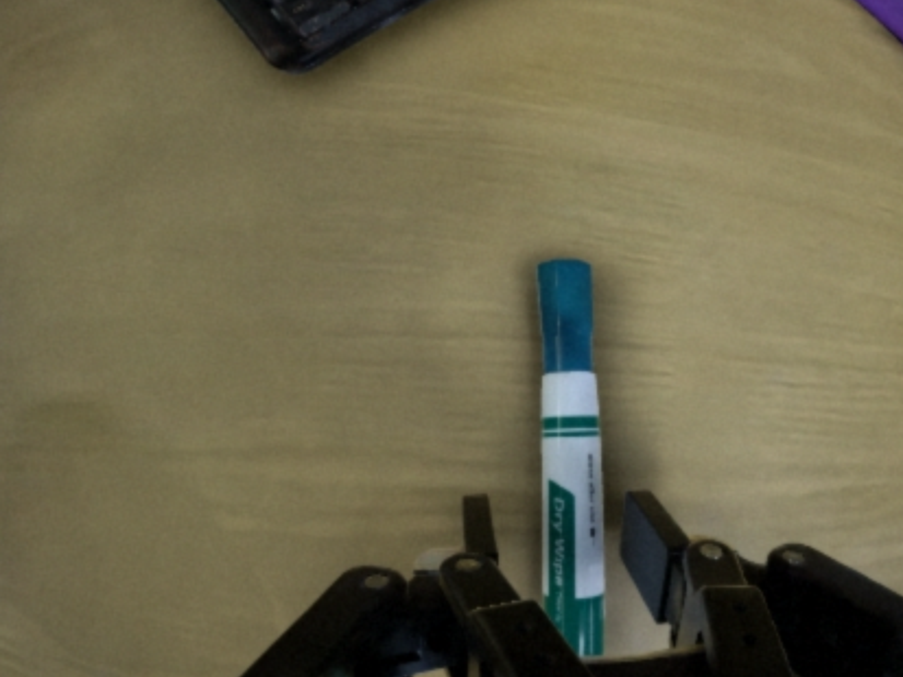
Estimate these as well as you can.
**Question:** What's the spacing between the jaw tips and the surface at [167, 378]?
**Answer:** 132 mm in a straight line.

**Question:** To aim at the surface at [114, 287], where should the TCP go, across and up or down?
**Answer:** Go 147 mm left and 68 mm up.

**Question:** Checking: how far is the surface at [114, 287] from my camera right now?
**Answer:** I'd say 188 mm.

